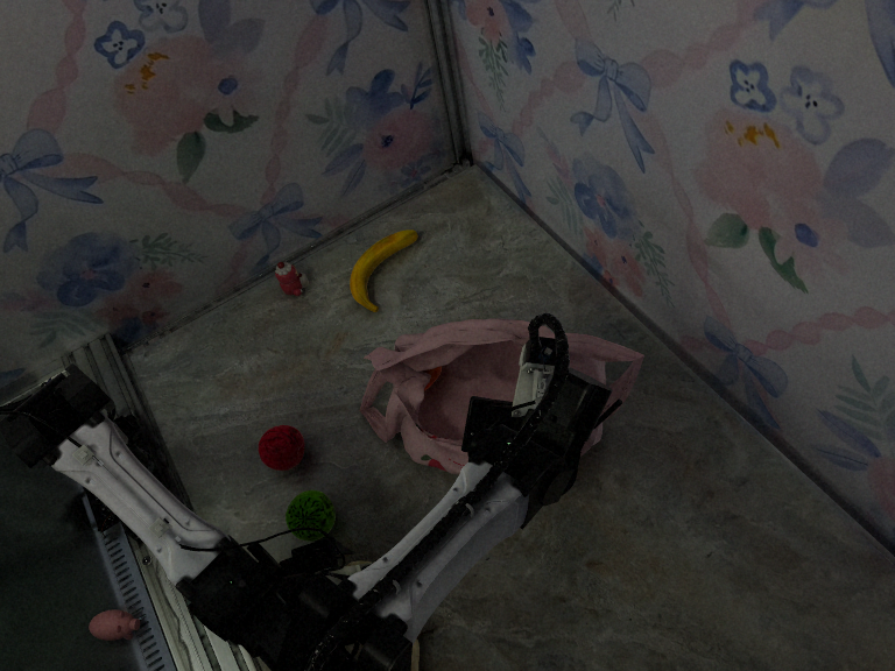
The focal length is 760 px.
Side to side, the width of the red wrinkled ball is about 2.5 in.
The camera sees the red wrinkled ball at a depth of 42.0 in.
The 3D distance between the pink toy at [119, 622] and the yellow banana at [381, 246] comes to 27.1 in.
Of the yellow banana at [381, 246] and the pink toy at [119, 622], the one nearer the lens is the pink toy.
